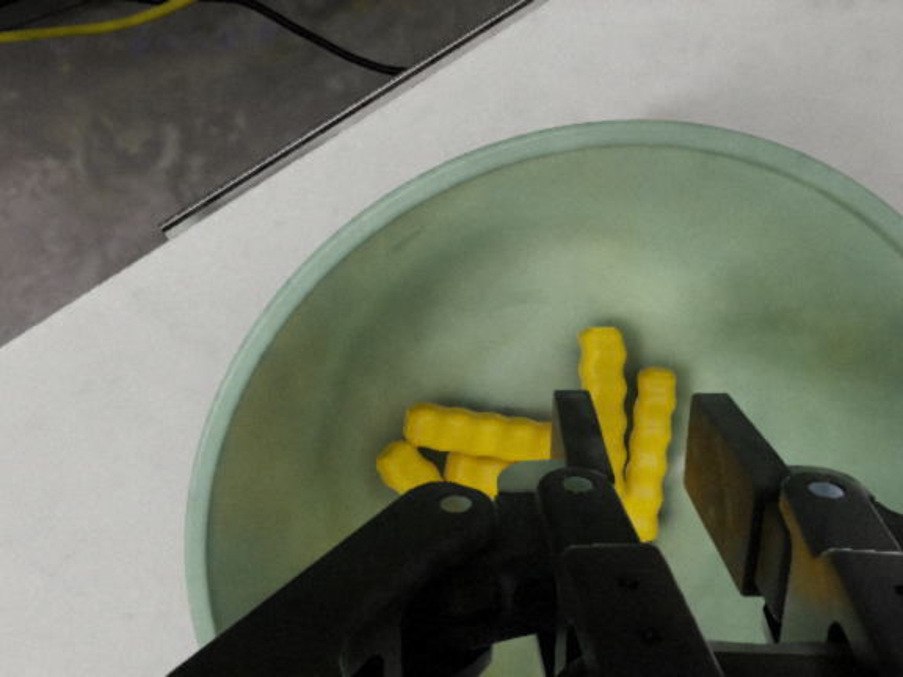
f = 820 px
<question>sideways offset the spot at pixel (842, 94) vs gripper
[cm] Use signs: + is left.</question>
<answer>-6.9</answer>
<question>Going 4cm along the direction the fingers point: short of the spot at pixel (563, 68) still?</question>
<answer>yep</answer>
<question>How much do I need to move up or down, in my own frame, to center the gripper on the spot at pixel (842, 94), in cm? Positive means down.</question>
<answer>-6.2</answer>
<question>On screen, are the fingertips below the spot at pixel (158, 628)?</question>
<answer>nope</answer>
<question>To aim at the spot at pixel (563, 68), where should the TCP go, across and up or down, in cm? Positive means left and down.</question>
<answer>1.1, -7.0</answer>
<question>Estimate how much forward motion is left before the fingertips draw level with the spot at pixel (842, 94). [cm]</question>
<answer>9.4</answer>
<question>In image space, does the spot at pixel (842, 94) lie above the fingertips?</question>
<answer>yep</answer>
